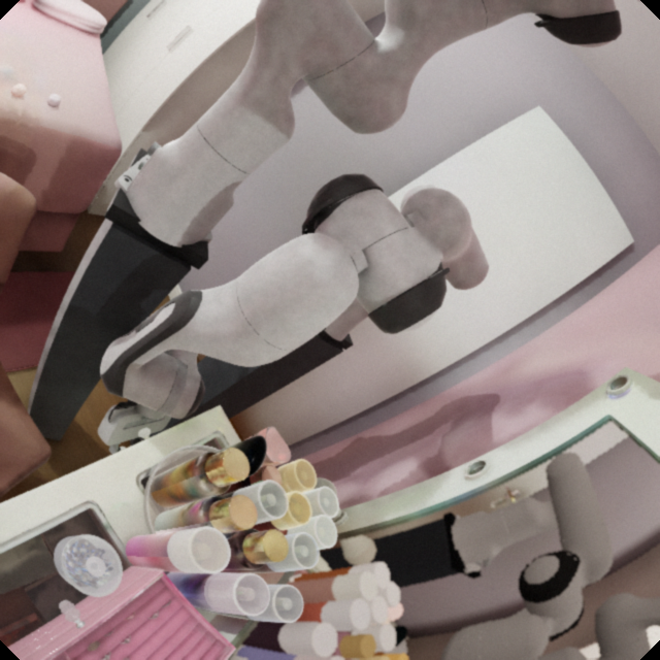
straight-line distance the spot at pixel [2, 442] to the white capped bottle located at [147, 549] ... 19.4 in
camera-nearest of the white capped bottle located at [147, 549] and the spot at pixel [327, 432] ... the white capped bottle located at [147, 549]
depth reading for the spot at pixel [234, 78] ... 44.8 in
depth to the spot at pixel [423, 44] ... 9.6 in
the spot at pixel [547, 311] z distance from camera ... 40.2 in
camera range to the spot at pixel [262, 133] ... 12.4 in
lens-to-spot at pixel [2, 442] distance ... 14.1 in
